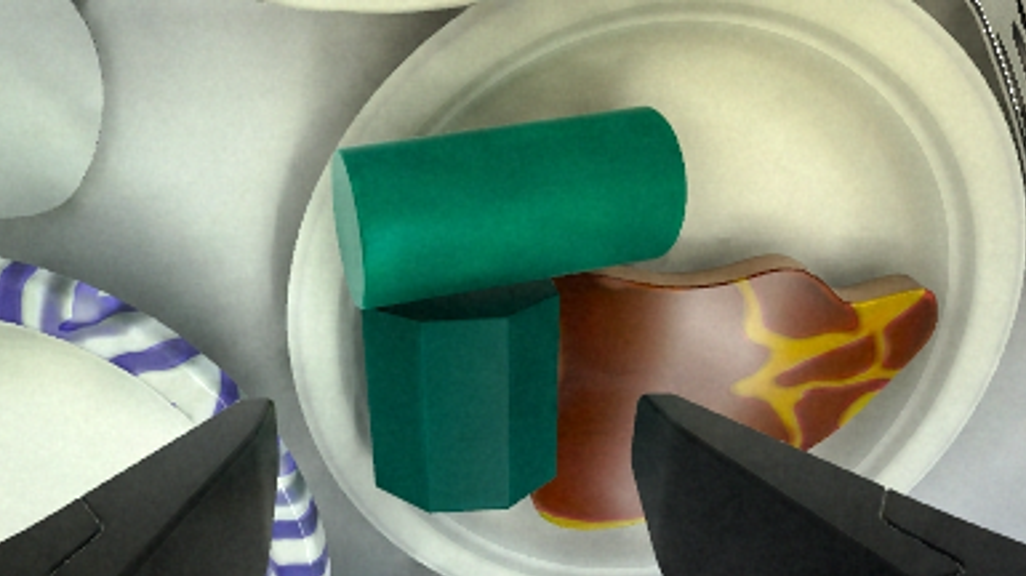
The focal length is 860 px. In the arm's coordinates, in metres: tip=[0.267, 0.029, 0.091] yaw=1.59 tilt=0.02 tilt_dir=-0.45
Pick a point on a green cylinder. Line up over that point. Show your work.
Green cylinder: at (558, 169)
Spot straight below the gripper: (438, 294)
Gap right in the picture ≈ 0.020 m
Gap up in the picture ≈ 0.022 m
Picture right, in the arm's axes = (cos(yaw), sin(yaw)) = (cos(1.59), sin(1.59)) = (-0.019, 1.000)
Picture up, in the arm's axes = (-sin(yaw), cos(yaw)) = (-1.000, -0.019)
Move = gap right · picture right + gap up · picture up = 0.020 · (-0.019, 1.000) + 0.022 · (-1.000, -0.019) = (-0.022, 0.020) m
Target = tip + move = (0.267, 0.029) + (-0.022, 0.020) = (0.245, 0.049) m
Length of the move = √((-0.022)² + 0.020²) = 0.030 m
Lined up before the move (within 0.02 m)? 0.030 ≥ 0.02, so no
